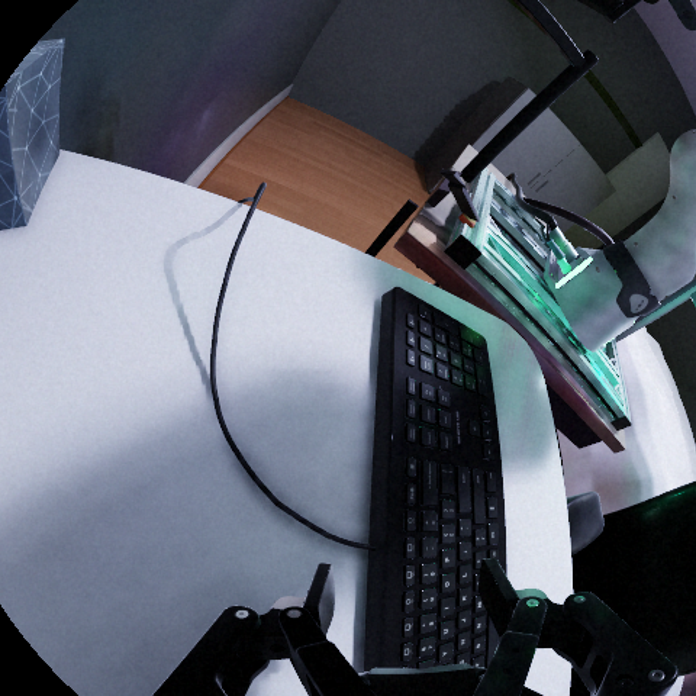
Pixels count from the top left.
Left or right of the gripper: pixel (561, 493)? right
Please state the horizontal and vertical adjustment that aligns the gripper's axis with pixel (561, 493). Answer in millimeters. right: 203, down: 47
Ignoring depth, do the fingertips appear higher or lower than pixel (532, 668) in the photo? higher
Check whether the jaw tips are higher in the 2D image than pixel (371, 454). no
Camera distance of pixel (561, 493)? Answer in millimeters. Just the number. 330
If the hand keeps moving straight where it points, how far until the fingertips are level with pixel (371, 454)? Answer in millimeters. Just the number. 85
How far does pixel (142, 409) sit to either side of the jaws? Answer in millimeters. left: 154
